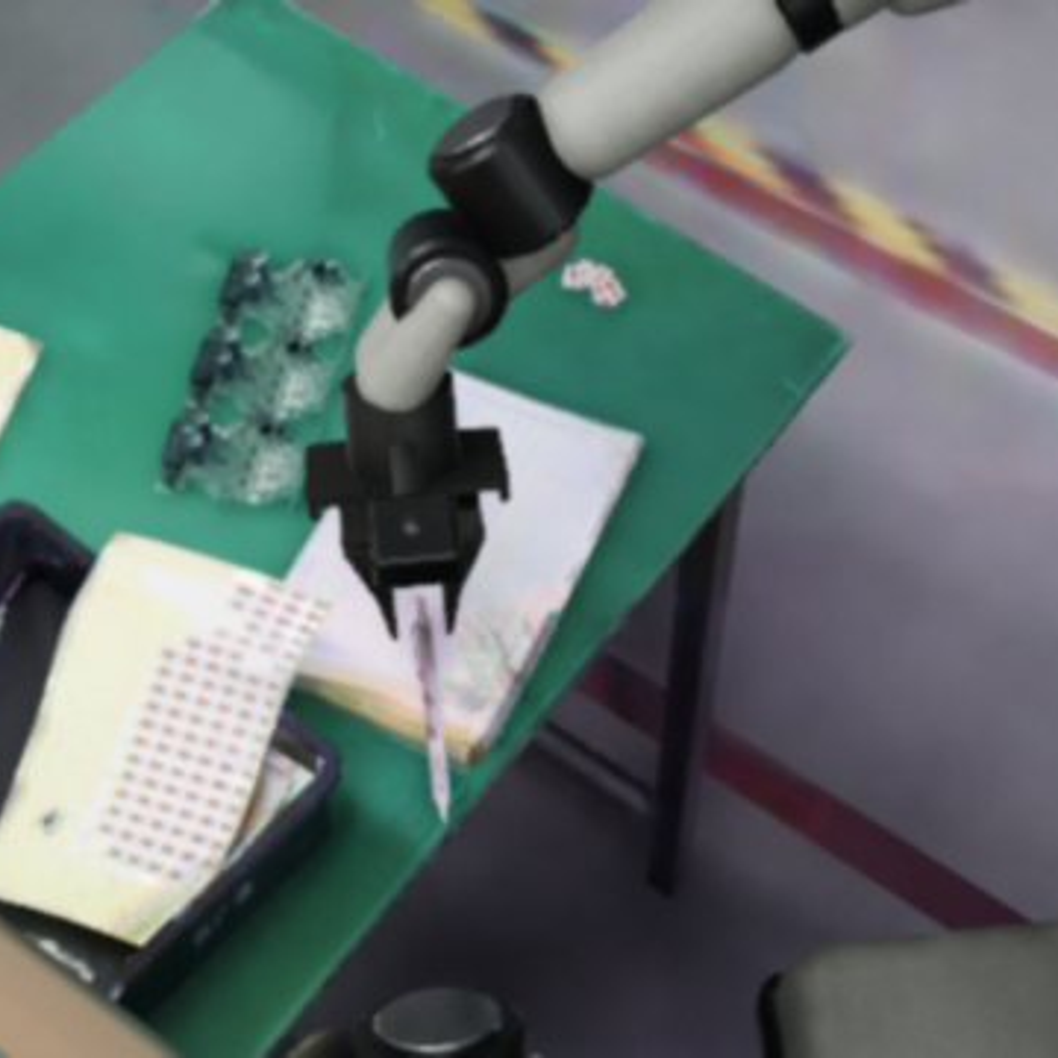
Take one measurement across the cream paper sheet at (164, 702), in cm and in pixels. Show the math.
Physical span ≈ 19.5 cm
Opposite edges: (79, 922), (220, 559)
Apparent span = √((220 − 79)² + (922 − 559)²) = 389 px
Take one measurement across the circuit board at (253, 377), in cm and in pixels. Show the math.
Physical span ≈ 8.2 cm
Opposite edges: (197, 359), (328, 401)
Apparent span = √((328 − 197)² + (401 − 359)²) = 138 px
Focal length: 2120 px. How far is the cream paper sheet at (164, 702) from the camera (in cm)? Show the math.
Depth = focal length × physical span / apparent span = 2120 × 19.5 / 389 = 106.3 cm
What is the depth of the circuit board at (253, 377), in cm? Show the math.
Depth = focal length × physical span / apparent span = 2120 × 8.2 / 138 = 126.0 cm
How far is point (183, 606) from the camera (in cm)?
108.4
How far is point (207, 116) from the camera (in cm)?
136.7
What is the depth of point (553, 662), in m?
1.159
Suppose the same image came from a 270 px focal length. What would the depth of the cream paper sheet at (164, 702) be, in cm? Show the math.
Depth = focal length × physical span / apparent span = 270 × 19.5 / 389 = 13.5 cm
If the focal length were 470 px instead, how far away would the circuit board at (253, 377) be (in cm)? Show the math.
Depth = focal length × physical span / apparent span = 470 × 8.2 / 138 = 27.9 cm
